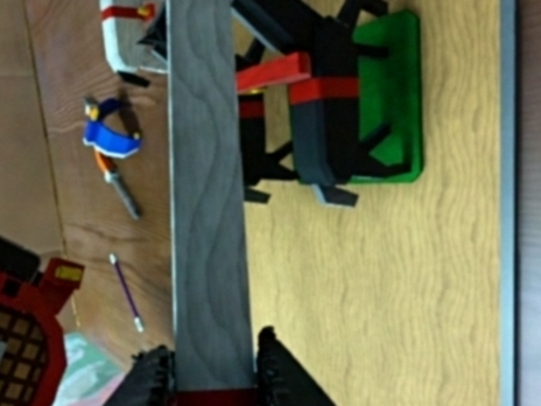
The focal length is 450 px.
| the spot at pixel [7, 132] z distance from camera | 90 centimetres |
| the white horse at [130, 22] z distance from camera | 44 centimetres |
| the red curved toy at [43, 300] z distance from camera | 19 centimetres |
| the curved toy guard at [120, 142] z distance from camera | 60 centimetres |
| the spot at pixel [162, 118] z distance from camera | 56 centimetres |
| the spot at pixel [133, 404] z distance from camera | 7 centimetres |
